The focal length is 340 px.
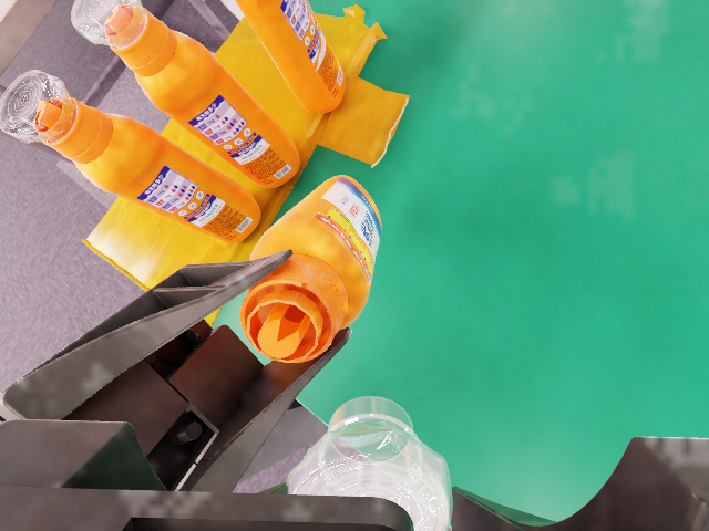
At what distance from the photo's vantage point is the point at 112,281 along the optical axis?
5.545 ft

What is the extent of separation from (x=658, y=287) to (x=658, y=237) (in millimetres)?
59

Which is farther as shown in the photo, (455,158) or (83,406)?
(455,158)

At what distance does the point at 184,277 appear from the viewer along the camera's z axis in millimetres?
212

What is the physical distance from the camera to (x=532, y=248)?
16.58 inches

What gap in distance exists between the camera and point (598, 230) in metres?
0.401

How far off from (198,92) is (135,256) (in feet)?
1.244

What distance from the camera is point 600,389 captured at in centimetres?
36.4

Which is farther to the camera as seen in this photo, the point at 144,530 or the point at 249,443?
the point at 249,443

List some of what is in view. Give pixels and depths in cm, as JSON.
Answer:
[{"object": "orange bottle", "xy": [348, 245], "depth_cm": 23.0}]

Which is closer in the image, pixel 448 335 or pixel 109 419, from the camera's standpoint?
pixel 109 419

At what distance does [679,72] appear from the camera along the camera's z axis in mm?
412

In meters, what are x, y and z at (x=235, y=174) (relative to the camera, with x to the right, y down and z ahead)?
(-0.203, -0.157, 0.603)

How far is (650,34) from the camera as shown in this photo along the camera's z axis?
0.435 meters

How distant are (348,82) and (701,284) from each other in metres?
0.553

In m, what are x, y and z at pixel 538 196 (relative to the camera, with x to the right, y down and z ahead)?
(0.239, -0.090, 0.433)

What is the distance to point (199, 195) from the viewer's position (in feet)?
1.467

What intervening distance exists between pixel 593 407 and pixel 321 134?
1.725 ft
